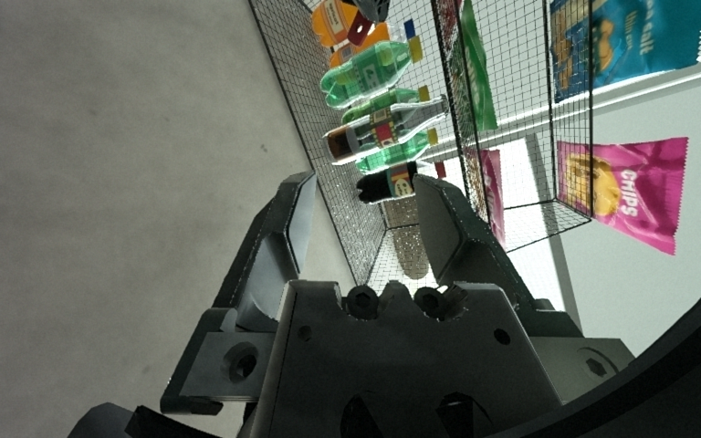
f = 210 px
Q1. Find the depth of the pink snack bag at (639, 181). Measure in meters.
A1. ~0.246 meters

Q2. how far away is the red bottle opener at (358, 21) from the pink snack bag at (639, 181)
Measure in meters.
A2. ~0.369 meters

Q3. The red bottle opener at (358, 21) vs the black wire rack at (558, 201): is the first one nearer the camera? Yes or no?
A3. yes

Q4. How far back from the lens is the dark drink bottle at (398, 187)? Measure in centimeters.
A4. ~37.5 centimeters

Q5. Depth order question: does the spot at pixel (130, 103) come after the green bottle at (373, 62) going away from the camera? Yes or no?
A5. no

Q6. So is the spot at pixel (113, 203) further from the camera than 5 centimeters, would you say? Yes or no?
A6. yes

